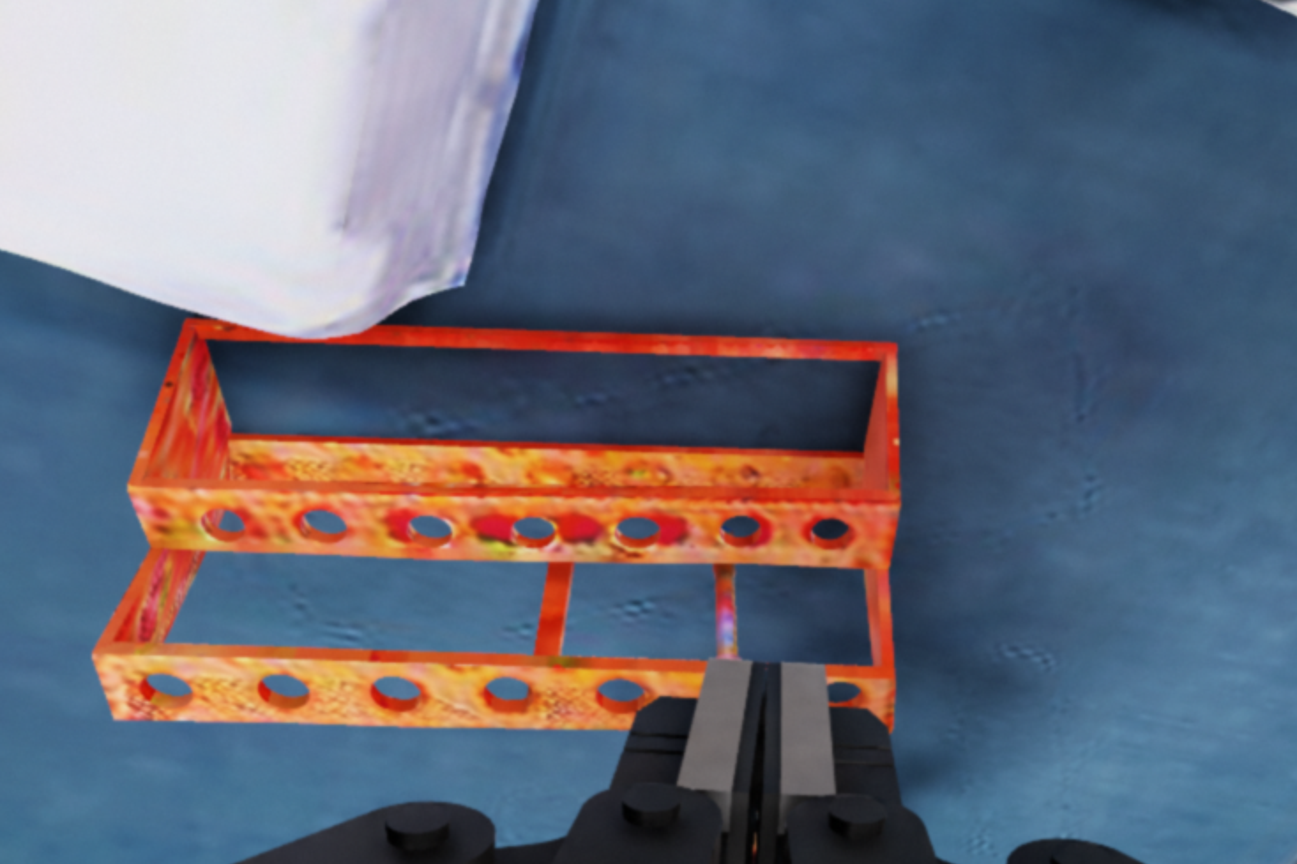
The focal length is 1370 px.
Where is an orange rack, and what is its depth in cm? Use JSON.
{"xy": [405, 485], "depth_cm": 32.3}
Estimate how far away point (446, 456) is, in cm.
37.8
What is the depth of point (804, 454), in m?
0.386
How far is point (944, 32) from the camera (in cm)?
31.3
